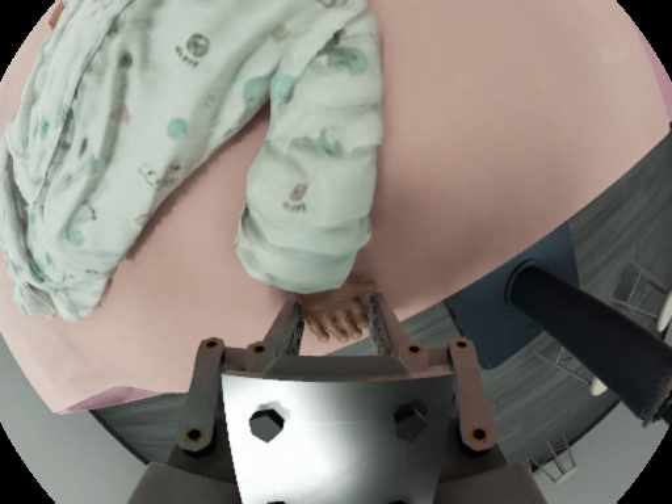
lens-to-baby doll at pixel (116,85) distance: 6.3 cm
more remote of the surface at (226,231) and the surface at (415,343): the surface at (226,231)
the surface at (603,298) observed depth: 102.4 cm
the surface at (499,158) z-depth: 13.6 cm
the surface at (618,193) depth (from camera): 84.4 cm
Euclidean distance the surface at (226,231) to the baby doll at pixel (116,85): 10.4 cm
